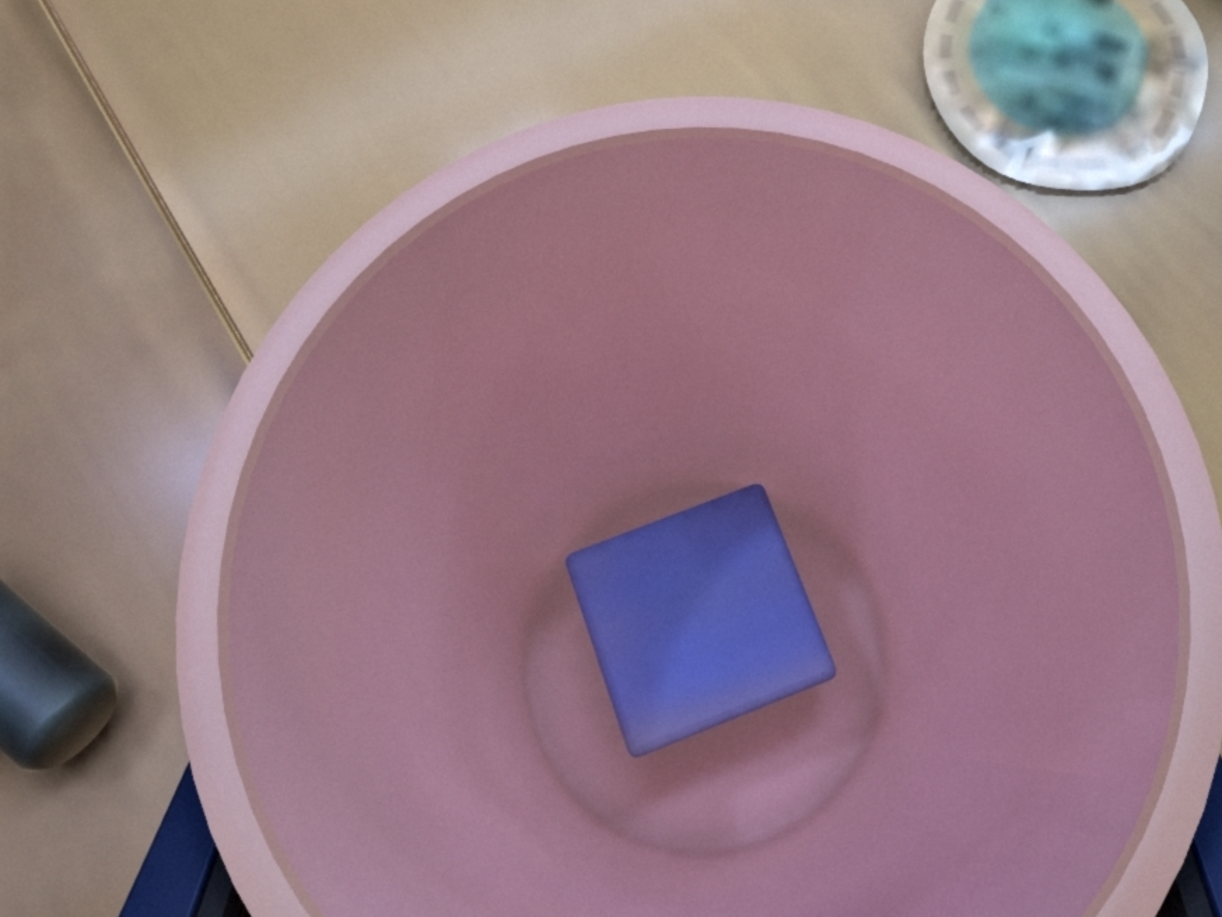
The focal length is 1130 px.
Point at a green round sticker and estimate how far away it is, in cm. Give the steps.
Pixel: (1110, 98)
Edge pixels: (923, 65), (1208, 65)
Size in the image = 1208 − 923 = 285 px
Real size ≈ 6.2 cm
Depth = focal length × real size ÷ size in the image = 1130 × 6.2 ÷ 285 = 24.6 cm
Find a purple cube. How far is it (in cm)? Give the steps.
Pixel: (686, 611)
Edge pixels: (597, 658), (800, 577)
Size in the image = √((800 − 597)² + (658 − 577)²) = 219 px
Real size ≈ 2.9 cm
Depth = focal length × real size ÷ size in the image = 1130 × 2.9 ÷ 219 = 15.0 cm
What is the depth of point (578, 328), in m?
0.126
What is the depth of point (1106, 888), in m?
0.078
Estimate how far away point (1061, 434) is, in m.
0.103
